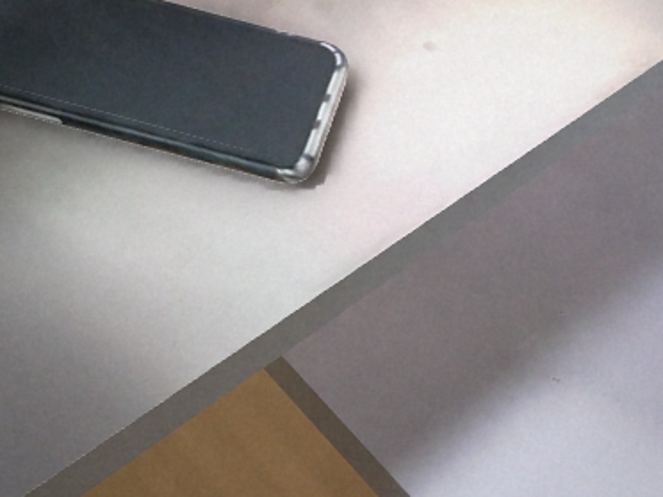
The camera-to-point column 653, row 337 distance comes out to 0.478m.
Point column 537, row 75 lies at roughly 0.425m from the camera.
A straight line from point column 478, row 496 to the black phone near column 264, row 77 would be 0.181m long.
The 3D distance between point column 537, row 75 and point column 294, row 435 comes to 0.684m.
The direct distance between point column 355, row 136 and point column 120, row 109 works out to 0.084m.
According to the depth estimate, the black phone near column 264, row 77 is 0.392m from the camera.
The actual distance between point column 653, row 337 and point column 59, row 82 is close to 0.274m.
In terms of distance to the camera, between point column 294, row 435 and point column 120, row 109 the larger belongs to point column 294, row 435.
